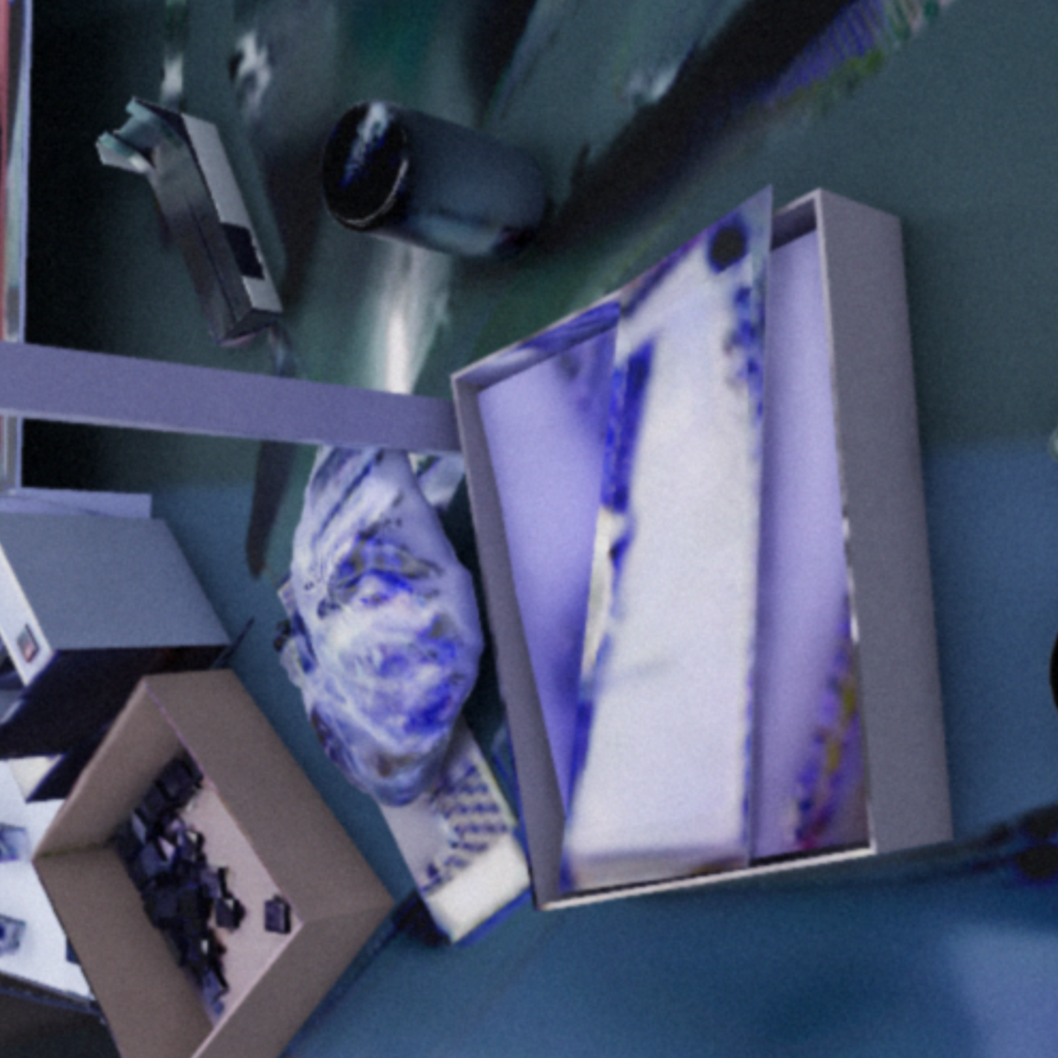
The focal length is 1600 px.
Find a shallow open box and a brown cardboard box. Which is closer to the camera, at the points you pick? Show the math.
Shallow open box: at (881, 652), depth ≈ 71.4 cm
Brown cardboard box: at (163, 1016), depth ≈ 108.3 cm
Comparison: 71.4 < 108.3
Closer to the camera: shallow open box
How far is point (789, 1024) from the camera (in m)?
0.81
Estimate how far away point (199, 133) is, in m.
1.08
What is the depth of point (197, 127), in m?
1.08
